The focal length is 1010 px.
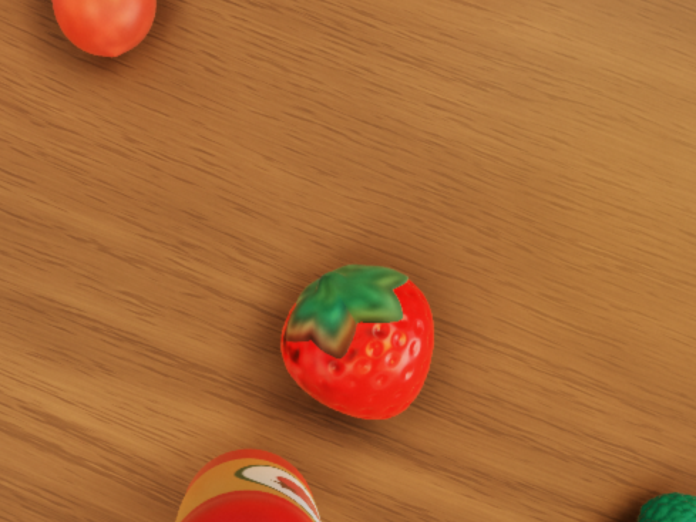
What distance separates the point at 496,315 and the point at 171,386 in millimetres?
90

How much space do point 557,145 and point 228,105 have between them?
0.090 meters

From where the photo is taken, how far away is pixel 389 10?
0.910 ft

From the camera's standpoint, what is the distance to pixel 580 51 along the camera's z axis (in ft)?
0.924

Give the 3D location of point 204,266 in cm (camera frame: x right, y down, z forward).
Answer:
(-3.9, 0.2, 27.1)

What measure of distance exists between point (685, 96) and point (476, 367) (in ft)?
0.305

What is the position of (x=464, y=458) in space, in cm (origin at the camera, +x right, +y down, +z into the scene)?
(3.1, 5.4, 27.5)

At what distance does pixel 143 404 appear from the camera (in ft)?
0.878

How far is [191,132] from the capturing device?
0.891ft

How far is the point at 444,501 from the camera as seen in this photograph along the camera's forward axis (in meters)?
0.274

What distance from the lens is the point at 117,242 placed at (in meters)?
0.269

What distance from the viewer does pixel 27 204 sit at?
26.7 centimetres

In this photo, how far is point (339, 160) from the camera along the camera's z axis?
0.275m

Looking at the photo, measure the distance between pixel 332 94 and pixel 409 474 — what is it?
10.5 cm
